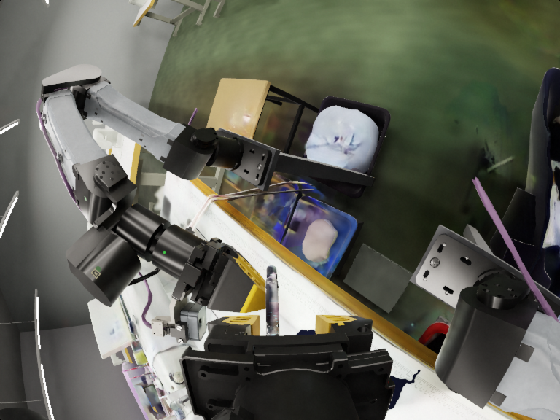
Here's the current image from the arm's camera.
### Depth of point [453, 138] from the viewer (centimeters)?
81.0 centimeters.

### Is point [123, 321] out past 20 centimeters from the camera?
Yes.

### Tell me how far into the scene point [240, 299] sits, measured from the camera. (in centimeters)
23.3 centimeters.

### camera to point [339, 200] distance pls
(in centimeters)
121.4 centimeters.

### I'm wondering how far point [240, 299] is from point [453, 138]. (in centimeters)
104.8 centimeters.

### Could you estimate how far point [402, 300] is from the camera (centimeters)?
97.6 centimeters.

